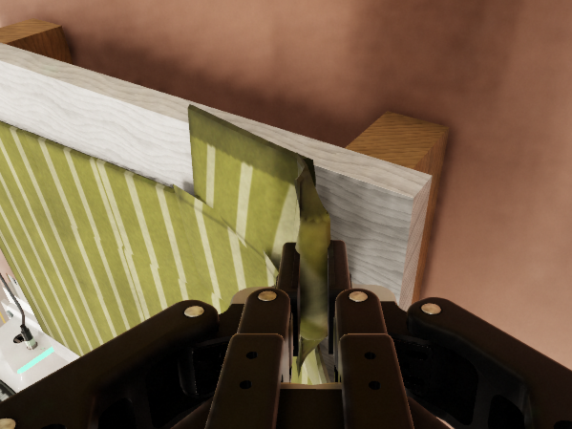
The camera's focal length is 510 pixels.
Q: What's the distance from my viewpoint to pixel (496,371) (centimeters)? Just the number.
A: 10.7
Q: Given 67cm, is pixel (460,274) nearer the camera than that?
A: yes
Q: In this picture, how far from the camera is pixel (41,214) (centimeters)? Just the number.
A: 42.1
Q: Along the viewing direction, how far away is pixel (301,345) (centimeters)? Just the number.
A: 19.1
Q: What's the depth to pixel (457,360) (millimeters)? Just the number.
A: 131
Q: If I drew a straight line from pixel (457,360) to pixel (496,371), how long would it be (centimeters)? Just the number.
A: 2.4
